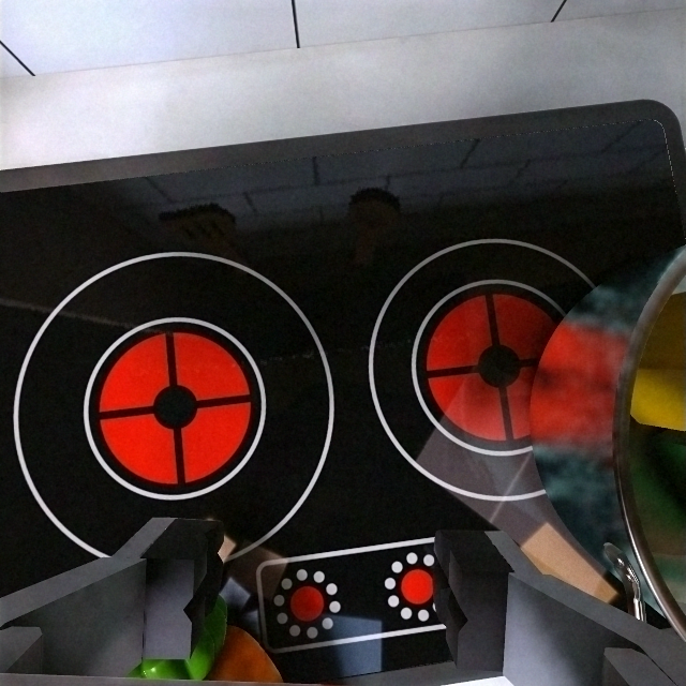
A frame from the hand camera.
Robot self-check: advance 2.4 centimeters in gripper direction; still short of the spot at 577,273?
Yes

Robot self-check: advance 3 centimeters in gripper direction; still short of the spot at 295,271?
Yes

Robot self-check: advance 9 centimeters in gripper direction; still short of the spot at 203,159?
No

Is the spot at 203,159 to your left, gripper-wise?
Yes

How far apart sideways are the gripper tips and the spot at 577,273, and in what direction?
Right: 3.4 inches

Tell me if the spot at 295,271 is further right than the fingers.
No

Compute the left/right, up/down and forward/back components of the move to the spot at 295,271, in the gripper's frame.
Left: 0.5 inches, then up: 2.8 inches, then forward: 1.8 inches

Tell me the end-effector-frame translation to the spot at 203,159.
Left: 1.8 inches, then up: 4.4 inches, then forward: 2.0 inches

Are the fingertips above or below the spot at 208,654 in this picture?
Above

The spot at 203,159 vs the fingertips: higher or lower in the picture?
Higher

